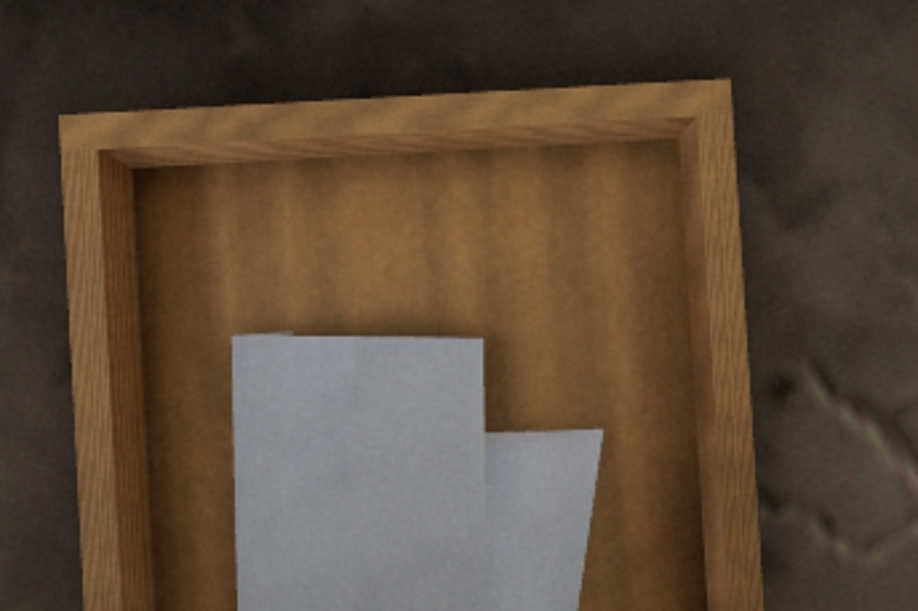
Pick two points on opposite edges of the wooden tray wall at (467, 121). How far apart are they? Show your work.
True size ≈ 14.9 cm
Opposite edges: (61, 143), (730, 107)
Size in the image = √((730 − 61)² + (143 − 107)²) = 670 px
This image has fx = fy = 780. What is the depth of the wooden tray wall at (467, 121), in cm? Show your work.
Depth = focal length × true size ÷ size in the image = 780 × 14.9 ÷ 670 = 17.3 cm
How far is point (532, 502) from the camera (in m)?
0.19
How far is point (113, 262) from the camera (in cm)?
17.8
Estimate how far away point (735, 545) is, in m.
0.17
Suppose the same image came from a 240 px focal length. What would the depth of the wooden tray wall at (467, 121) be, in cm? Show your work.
Depth = focal length × true size ÷ size in the image = 240 × 14.9 ÷ 670 = 5.3 cm
